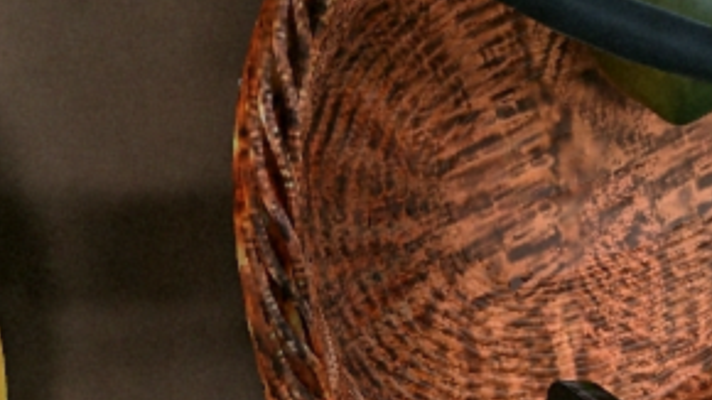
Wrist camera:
What's farther from the viewpoint: the point at [30, 168] or the point at [398, 241]?

point at [398, 241]

Okay, the point at [639, 180] versus the point at [435, 342]: which one's closer to the camera?

point at [435, 342]

How much is the distance from the point at [202, 62] to the point at [639, 180]? Use centimetres. Roughly is fine. Number only.

16

Who's farther from the camera here, the point at [261, 256] or the point at [202, 62]?

point at [202, 62]

i need the depth for the point at [165, 229]
Use centimetres. Roughly is fine. Number only.

20

how far is it the point at [30, 168] to the point at [398, 241]
Use centimetres. Roughly is fine. Number only.

11

